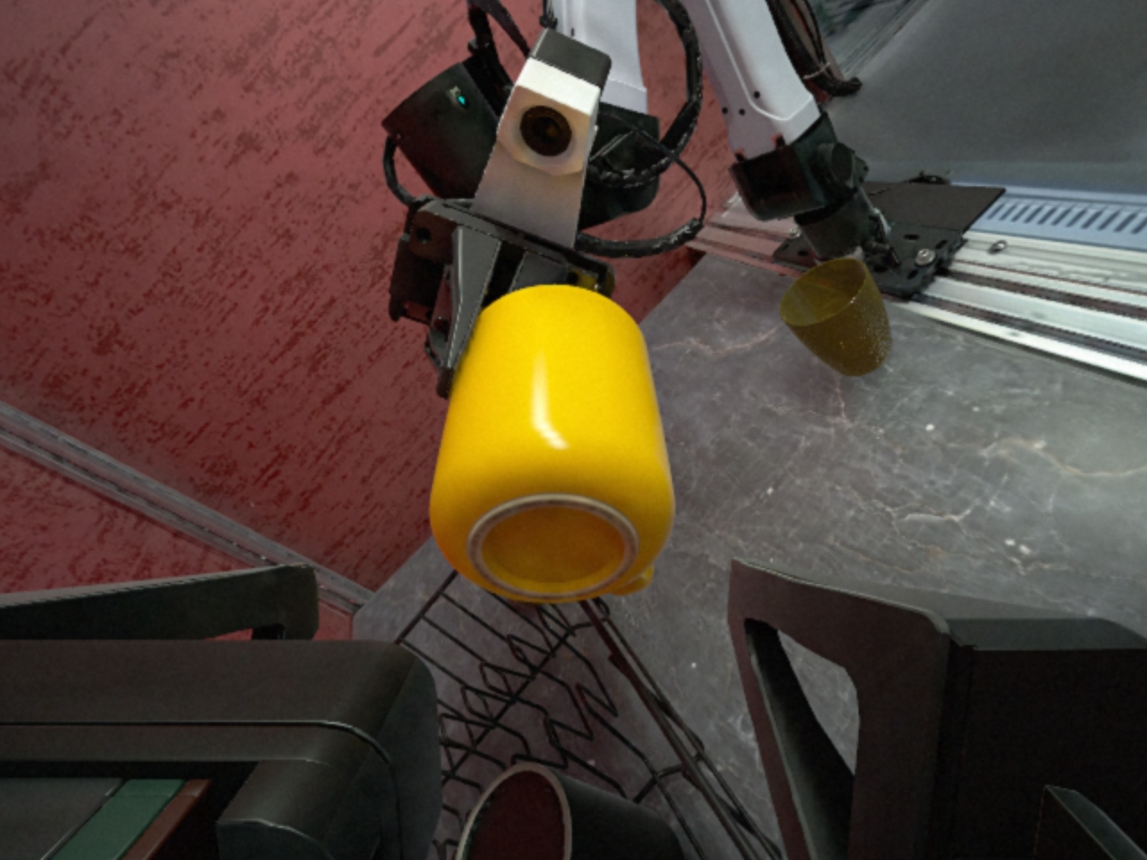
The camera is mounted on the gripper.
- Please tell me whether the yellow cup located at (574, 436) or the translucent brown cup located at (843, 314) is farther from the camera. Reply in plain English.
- The translucent brown cup sits farther back.
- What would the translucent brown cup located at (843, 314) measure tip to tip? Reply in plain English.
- It's 0.099 m long.
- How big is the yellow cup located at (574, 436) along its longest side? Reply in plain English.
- Estimated 0.116 m.
